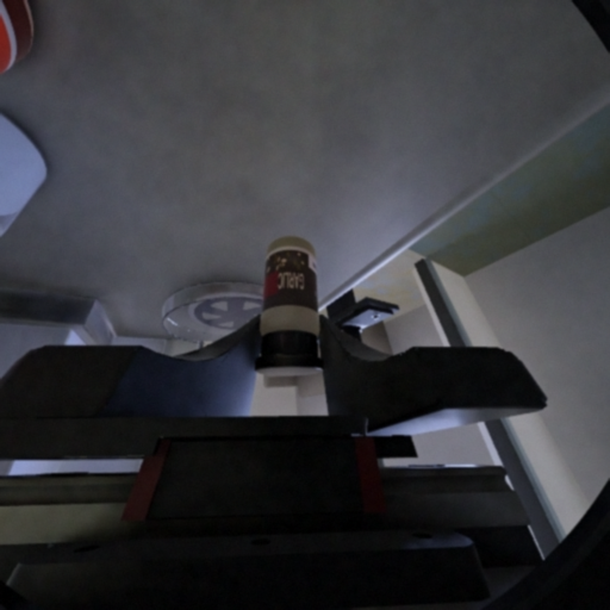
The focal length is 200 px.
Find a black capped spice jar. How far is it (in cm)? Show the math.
Position in the image: (282, 265)
Edge pixels: (263, 285), (316, 285)
Size in pixels = 316 - 263 = 53 px
True size ≈ 3.7 cm
Distance = focal length · true size / size in pixels = 200 · 3.7 / 53 = 14.0 cm
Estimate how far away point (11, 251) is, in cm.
19.2
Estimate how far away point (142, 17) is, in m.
0.089
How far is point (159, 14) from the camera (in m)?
0.089
